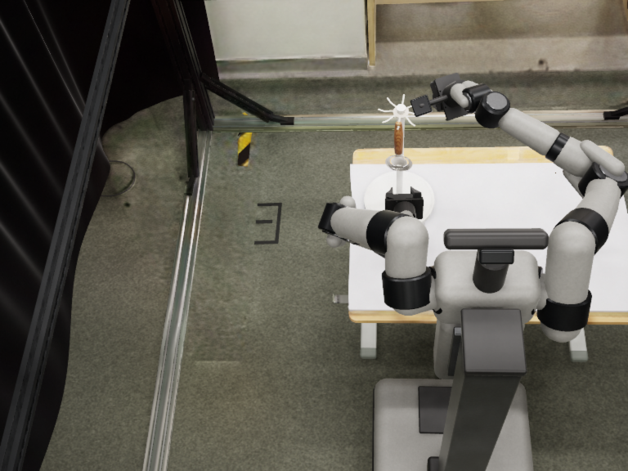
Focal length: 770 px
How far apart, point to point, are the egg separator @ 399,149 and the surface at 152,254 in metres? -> 1.34
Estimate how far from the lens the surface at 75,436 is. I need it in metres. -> 2.65
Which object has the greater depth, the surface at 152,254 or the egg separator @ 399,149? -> surface at 152,254
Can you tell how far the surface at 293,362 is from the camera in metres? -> 2.72
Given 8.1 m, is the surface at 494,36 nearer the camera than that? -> yes
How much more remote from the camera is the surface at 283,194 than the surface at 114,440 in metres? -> 0.48
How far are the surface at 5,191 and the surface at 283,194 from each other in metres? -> 1.09
